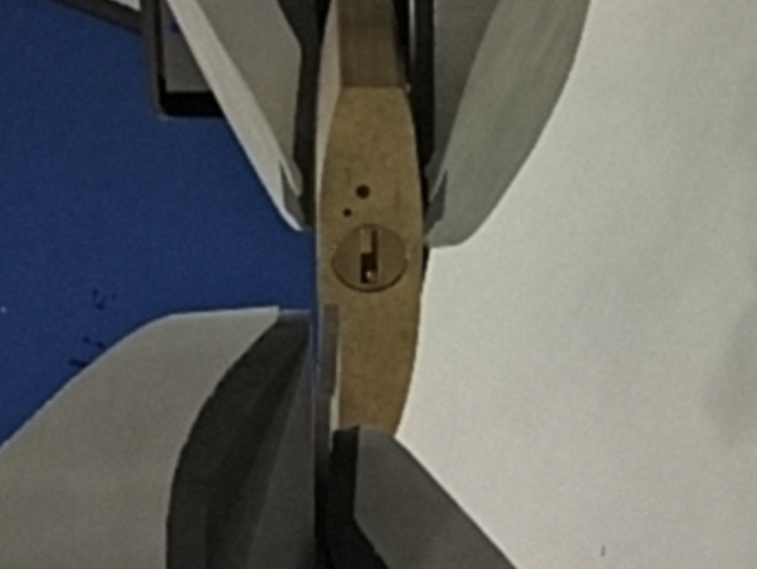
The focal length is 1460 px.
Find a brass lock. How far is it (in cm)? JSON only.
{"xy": [368, 129], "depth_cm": 15.3}
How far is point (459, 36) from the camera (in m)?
0.161
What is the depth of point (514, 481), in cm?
50.9
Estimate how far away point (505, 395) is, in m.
0.543
